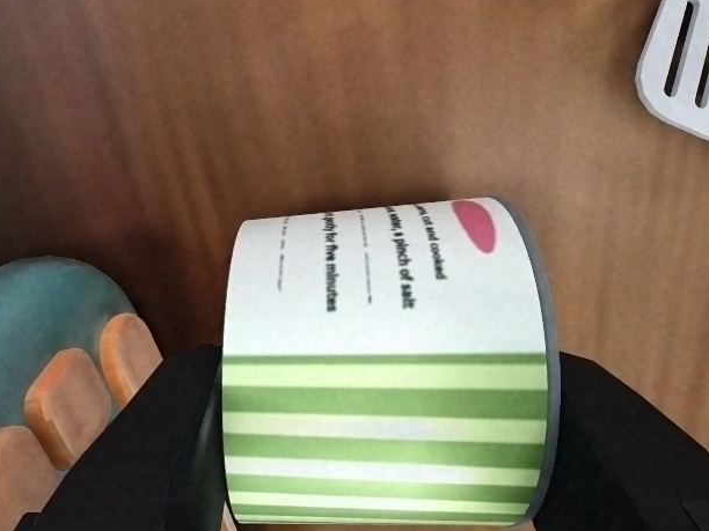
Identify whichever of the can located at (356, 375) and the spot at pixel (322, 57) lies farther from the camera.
My answer is the spot at pixel (322, 57).
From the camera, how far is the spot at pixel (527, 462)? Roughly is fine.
8 centimeters.
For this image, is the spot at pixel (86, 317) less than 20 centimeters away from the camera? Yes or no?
Yes
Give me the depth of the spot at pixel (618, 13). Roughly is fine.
Roughly 12 centimeters from the viewpoint.
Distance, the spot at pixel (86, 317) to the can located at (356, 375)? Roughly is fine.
~6 centimeters
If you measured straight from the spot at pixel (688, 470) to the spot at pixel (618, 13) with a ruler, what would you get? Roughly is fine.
It comes to 10 centimeters.
